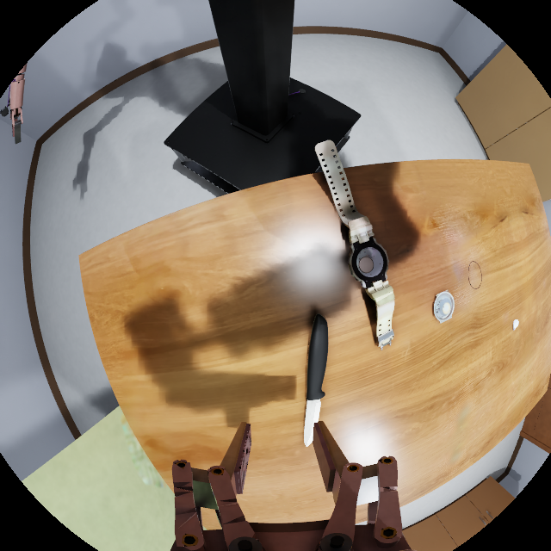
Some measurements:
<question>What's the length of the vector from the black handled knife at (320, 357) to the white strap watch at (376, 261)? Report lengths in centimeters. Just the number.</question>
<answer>13.3</answer>
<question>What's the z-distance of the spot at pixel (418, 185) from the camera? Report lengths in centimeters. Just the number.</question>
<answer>26.8</answer>
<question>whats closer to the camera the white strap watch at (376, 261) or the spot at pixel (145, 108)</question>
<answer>white strap watch at (376, 261)</answer>
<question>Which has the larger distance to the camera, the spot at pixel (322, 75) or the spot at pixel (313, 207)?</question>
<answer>spot at pixel (322, 75)</answer>
